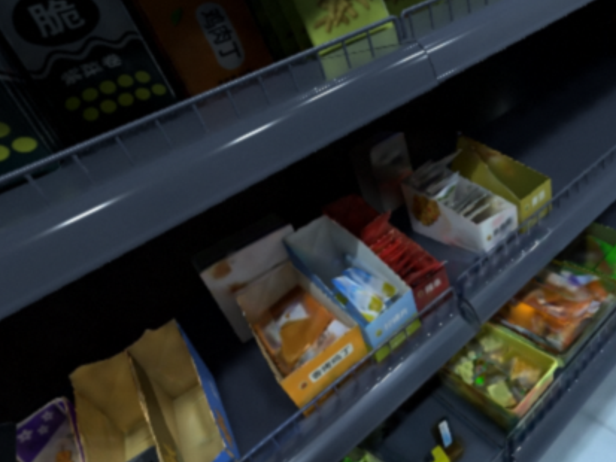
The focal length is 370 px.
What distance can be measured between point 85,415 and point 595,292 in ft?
3.287

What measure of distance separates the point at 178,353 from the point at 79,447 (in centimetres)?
15.2

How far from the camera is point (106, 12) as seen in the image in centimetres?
52.6

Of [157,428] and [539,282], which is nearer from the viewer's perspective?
[157,428]

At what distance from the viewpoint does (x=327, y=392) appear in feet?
1.599

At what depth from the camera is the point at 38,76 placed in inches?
20.16

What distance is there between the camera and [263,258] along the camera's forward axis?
0.605 metres

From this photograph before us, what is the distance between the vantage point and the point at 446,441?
0.730 m

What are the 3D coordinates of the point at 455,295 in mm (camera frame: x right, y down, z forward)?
(221, 97, 543)

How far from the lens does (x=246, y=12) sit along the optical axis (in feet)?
1.981

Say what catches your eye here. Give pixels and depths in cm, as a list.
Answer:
- white box (240, 249): 59.1 cm
- orange snack box (299, 383): 46.5 cm
- display box (203, 418): 53.7 cm

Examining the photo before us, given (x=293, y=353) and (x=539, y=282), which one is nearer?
(x=293, y=353)

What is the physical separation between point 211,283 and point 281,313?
0.117 m

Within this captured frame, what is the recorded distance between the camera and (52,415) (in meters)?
0.497

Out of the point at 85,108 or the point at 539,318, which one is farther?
the point at 539,318

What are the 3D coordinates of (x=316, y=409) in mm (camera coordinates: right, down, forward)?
(13, 222, 468)

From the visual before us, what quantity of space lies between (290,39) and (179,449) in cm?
63.4

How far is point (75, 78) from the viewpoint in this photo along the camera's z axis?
510mm
